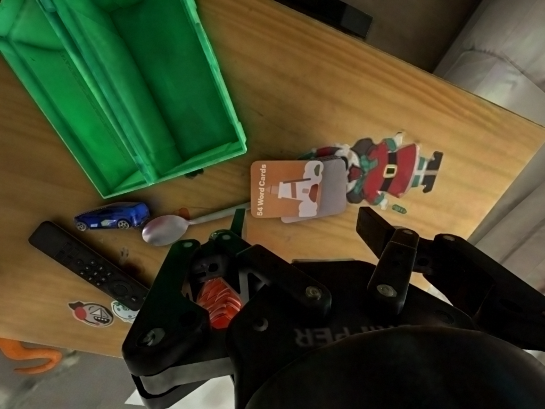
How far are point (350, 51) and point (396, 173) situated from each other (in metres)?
0.133

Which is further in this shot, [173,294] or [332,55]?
[332,55]

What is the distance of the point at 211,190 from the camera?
234mm

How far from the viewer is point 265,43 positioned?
0.184m

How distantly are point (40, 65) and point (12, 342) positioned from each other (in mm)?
1005

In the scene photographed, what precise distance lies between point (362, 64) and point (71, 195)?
1.088 ft

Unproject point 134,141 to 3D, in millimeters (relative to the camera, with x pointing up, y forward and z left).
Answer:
(48, 157, 104)

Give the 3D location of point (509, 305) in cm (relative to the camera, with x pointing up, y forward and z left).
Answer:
(-3.5, 7.3, -8.2)

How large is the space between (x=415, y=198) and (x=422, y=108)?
0.321ft

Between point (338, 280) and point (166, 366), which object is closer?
point (166, 366)

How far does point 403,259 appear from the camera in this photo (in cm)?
8.7

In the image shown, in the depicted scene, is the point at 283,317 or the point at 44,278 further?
the point at 44,278

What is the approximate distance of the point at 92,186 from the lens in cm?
22.8

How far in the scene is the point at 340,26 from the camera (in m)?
0.870

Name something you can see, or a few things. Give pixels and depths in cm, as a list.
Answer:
- orange toy (17, 349): 68.8 cm
- silver spoon (156, 234): 24.2 cm
- black remote (46, 244): 24.2 cm
- card (296, 178): 20.2 cm

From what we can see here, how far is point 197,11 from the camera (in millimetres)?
174

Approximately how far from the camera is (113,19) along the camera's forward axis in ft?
0.568

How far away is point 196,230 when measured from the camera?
0.253 meters
